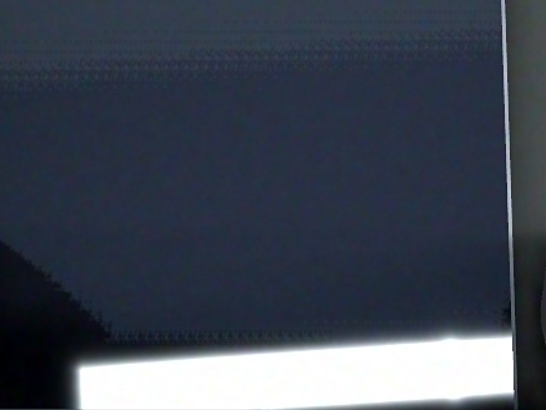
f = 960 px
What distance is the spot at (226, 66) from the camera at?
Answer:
Roughly 137 millimetres
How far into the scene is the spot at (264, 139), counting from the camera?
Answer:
Roughly 135 millimetres
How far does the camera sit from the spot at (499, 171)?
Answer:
Roughly 133 millimetres
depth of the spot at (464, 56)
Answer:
Roughly 135 millimetres
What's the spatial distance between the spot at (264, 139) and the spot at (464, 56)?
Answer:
Roughly 30 millimetres
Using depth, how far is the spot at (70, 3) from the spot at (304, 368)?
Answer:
Roughly 62 millimetres
